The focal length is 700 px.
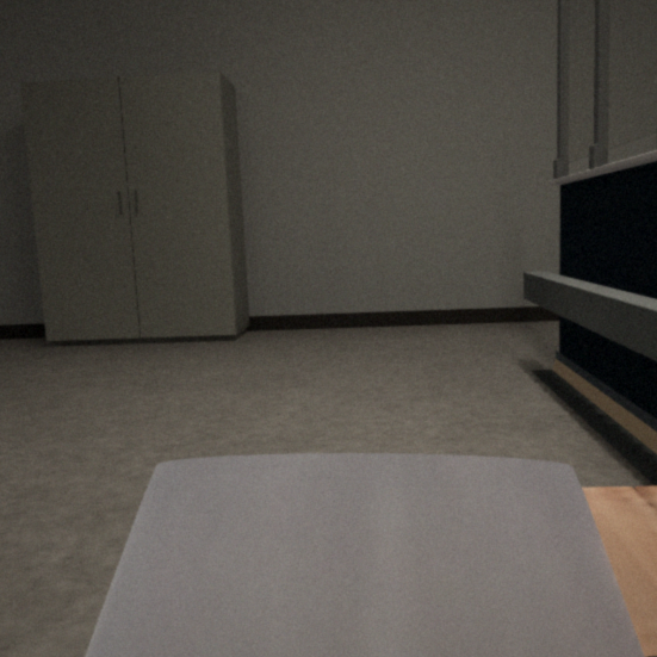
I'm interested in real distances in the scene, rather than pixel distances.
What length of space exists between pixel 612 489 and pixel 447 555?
503mm

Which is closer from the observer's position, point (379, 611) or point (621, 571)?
point (379, 611)

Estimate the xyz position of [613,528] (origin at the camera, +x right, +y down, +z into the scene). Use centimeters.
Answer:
(18.4, 13.0, 44.5)

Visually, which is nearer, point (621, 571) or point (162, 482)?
point (162, 482)

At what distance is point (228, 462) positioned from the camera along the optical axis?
6.8 cm

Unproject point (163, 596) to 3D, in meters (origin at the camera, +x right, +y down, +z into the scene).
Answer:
(-0.015, 0.025, 0.064)

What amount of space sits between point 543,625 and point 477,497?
12mm

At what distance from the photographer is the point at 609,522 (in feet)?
1.488

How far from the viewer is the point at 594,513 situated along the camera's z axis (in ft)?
1.541

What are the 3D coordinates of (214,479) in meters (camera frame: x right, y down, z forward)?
(-0.011, 0.015, 0.067)

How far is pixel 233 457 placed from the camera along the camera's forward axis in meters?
0.068

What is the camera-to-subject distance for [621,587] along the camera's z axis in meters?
0.373

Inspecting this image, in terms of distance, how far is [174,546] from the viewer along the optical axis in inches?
2.61

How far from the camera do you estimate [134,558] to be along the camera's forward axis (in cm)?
7.1

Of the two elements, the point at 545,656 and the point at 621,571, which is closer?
the point at 545,656

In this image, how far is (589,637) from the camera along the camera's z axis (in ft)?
0.203

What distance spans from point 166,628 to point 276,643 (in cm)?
1.1

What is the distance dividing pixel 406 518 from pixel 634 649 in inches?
1.13

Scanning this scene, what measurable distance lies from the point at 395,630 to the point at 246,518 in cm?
1.6

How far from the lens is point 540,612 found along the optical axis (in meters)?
0.060
